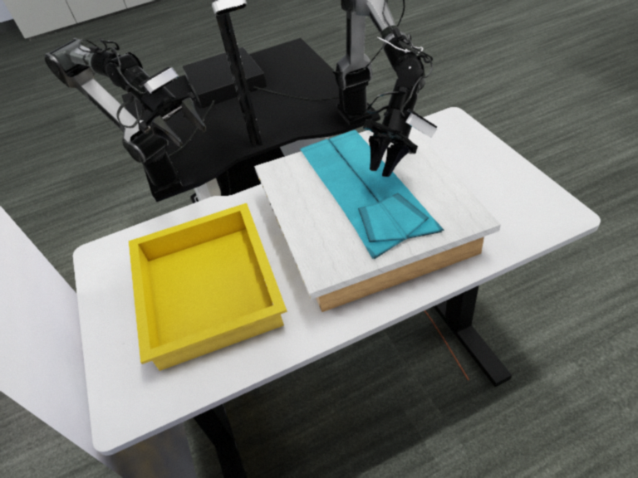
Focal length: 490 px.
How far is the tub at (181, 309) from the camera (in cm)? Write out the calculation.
True span ~ 30.0 cm
Opposite edges: (135, 309), (268, 260)
Apparent span = sqrt((268 - 135)**2 + (309 - 260)**2) = 142 px
Distance = focal length * true span / apparent span = 490 * 30.0 / 142 = 103.5 cm
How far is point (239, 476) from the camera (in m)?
1.547
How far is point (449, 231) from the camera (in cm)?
103.7
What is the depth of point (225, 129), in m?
1.577
